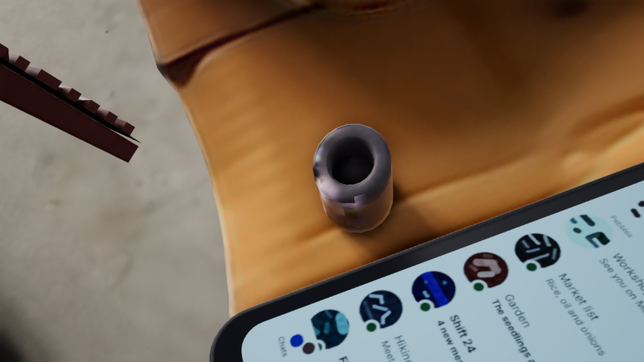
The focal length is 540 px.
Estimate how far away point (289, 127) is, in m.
0.188
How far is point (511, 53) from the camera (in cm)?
19.1
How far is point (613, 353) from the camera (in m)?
0.110
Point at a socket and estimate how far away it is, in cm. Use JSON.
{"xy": [343, 183], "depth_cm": 16.0}
